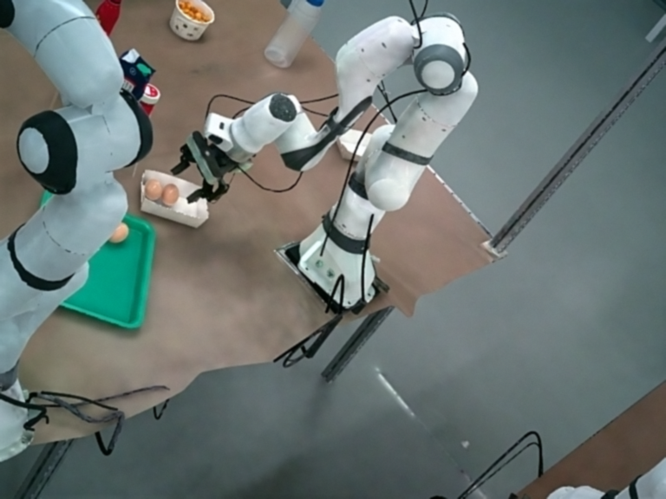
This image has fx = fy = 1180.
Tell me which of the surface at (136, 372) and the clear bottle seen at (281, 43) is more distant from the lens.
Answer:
clear bottle seen at (281, 43)
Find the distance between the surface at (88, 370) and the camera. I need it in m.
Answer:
2.4
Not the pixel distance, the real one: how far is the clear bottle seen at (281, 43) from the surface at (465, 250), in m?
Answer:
0.8
